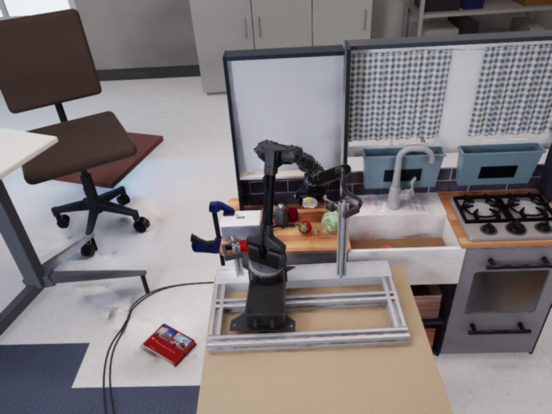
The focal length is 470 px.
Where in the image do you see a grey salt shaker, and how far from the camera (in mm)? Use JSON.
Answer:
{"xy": [281, 212], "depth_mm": 1466}

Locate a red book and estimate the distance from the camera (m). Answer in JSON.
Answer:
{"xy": [169, 338], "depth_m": 1.797}

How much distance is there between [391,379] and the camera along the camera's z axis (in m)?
1.054

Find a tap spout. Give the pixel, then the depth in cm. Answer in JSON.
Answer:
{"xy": [398, 180], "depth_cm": 148.5}

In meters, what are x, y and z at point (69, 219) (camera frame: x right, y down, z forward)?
(-1.076, 0.066, 2.467)

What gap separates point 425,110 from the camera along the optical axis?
1420 millimetres

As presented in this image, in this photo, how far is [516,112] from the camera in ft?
4.660

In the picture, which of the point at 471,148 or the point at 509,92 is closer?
the point at 509,92

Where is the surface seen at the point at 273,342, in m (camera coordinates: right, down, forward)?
(-0.006, 0.321, 1.118)

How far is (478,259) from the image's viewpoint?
1.412 metres

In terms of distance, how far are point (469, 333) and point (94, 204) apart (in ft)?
5.820

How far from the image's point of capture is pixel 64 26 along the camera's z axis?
7.106 ft

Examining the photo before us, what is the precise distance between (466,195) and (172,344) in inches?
46.07

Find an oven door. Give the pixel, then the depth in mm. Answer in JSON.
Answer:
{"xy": [492, 299], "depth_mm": 1524}

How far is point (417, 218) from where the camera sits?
59.94 inches

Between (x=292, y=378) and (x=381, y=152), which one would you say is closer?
(x=292, y=378)

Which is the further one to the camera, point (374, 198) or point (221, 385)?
point (374, 198)

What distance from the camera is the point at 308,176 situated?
4.573 feet

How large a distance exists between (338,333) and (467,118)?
783 mm

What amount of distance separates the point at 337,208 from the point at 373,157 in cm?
35.8

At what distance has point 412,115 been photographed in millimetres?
1423
